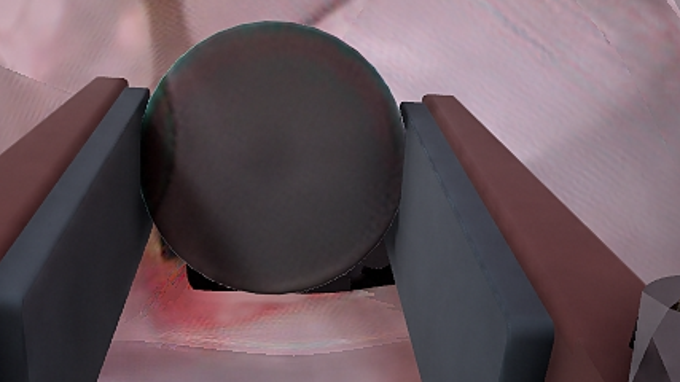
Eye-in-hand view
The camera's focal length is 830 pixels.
Need depth of the dark grey disc seen at <239, 115> from the camera. Use cm. -> 9.9 cm.
How wide is the dark grey disc seen at <239, 115> where the fingers would close on it? Use cm. -> 3.2 cm.
